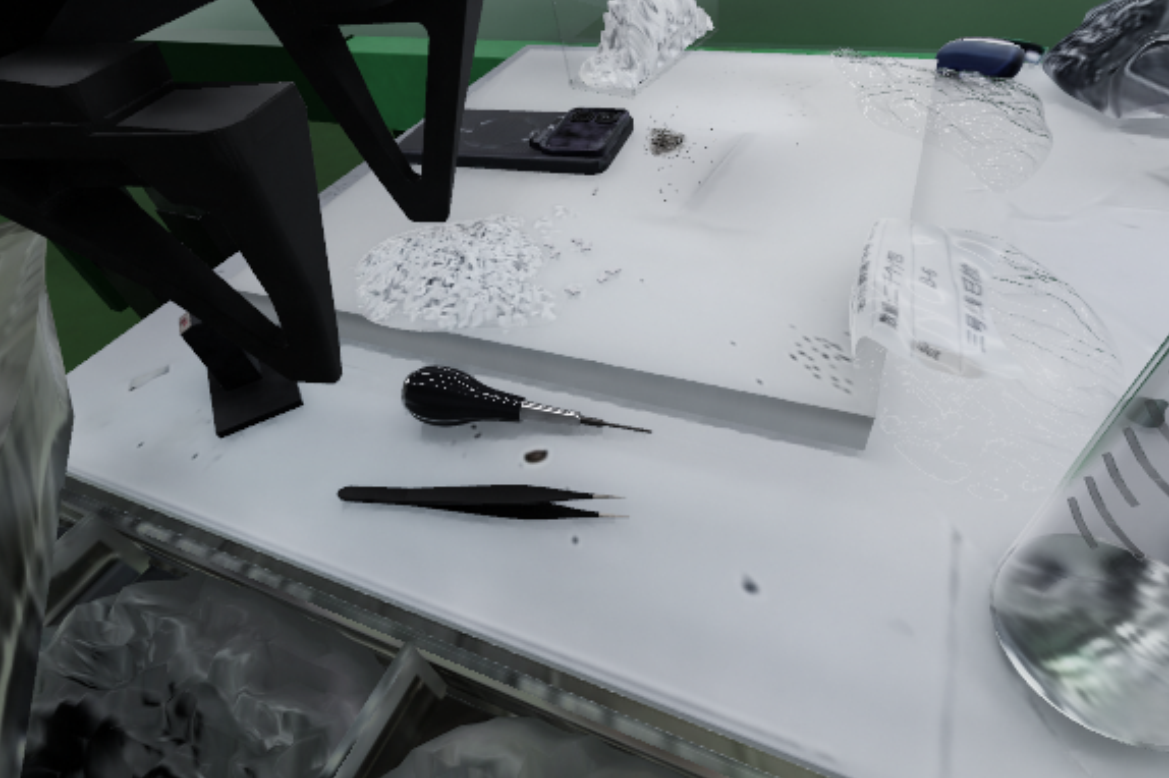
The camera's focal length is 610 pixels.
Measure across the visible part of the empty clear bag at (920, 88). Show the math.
Physical size ≈ 16.1 cm
Endpoints: (850, 48), (1046, 160)
Size in pixels = √((1046 − 850)² + (160 − 48)²) = 226 px
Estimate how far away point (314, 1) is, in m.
0.123
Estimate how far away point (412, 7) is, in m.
0.167
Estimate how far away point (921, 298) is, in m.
0.247
